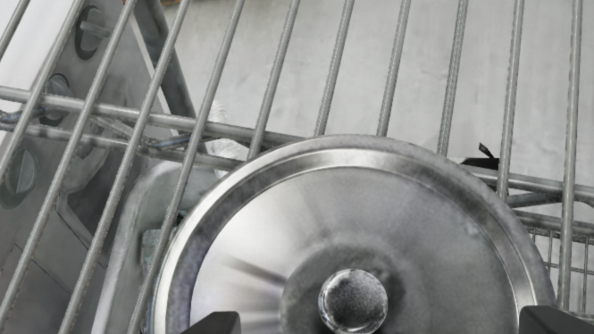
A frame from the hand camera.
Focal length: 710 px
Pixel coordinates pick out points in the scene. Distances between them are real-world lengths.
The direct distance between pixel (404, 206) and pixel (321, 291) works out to three centimetres.
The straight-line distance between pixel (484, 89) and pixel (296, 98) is twenty-nine centimetres.
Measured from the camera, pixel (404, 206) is nineteen centimetres away.
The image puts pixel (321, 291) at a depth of seventeen centimetres.
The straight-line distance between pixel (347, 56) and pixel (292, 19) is eighty-nine centimetres.
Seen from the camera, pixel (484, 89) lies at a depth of one hundred ten centimetres.
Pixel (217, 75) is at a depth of twenty-five centimetres.
